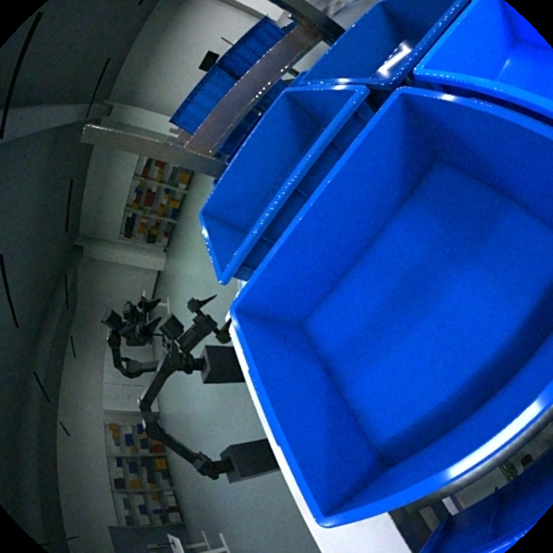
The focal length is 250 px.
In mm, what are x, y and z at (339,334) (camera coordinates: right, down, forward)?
(116, 108, 438)

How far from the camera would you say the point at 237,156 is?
648 mm

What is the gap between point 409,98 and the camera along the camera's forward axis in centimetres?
26.1

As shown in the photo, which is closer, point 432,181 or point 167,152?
point 432,181

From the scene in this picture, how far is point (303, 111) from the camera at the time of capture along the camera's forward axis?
621mm

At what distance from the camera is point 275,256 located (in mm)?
376

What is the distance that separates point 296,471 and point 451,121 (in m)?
0.491

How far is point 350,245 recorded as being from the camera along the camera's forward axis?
42.0 cm

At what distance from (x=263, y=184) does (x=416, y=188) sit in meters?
0.473

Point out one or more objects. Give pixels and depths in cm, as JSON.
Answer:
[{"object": "blue bin", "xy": [347, 339], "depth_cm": 42.1}]

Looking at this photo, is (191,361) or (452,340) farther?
(191,361)

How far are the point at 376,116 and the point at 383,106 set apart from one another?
22 mm

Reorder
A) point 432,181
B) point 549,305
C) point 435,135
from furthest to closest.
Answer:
point 432,181 > point 435,135 > point 549,305

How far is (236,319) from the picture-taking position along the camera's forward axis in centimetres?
40.2

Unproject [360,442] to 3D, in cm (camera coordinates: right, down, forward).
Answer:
(13.1, 26.0, 30.9)

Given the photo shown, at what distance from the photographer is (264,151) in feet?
2.187

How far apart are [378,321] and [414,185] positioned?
257 mm

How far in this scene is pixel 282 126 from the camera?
633 mm
